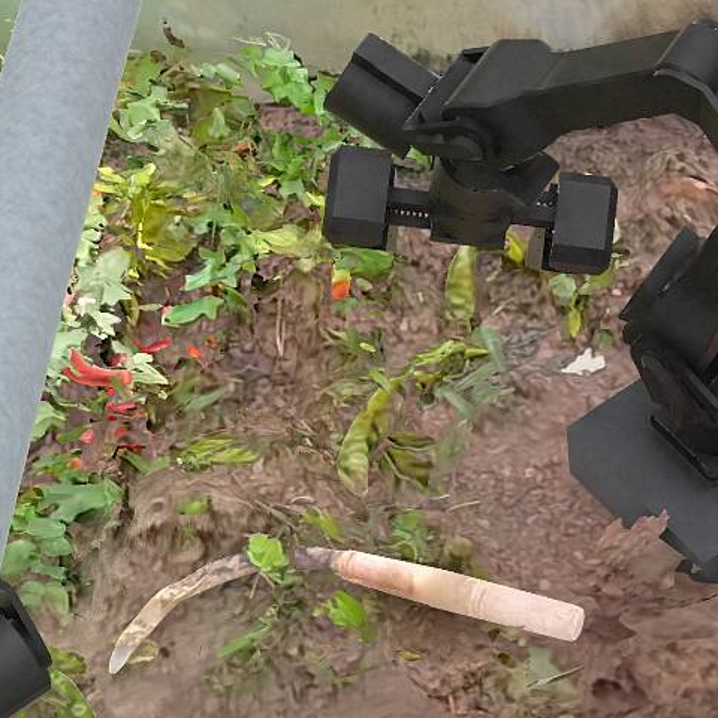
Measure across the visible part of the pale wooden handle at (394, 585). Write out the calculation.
True size ≈ 19.4 cm
Edges: (294, 558), (578, 635)
Size in the image = √((578 - 294)² + (635 - 558)²) = 294 px
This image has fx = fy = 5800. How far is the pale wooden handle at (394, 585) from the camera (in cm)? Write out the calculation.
Distance = focal length · true size / size in the image = 5800 · 19.4 / 294 = 382.7 cm
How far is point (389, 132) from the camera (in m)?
3.634
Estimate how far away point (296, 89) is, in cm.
384.8
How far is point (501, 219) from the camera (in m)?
3.678
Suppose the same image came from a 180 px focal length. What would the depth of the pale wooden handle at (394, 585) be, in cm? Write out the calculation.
Distance = focal length · true size / size in the image = 180 · 19.4 / 294 = 11.9 cm
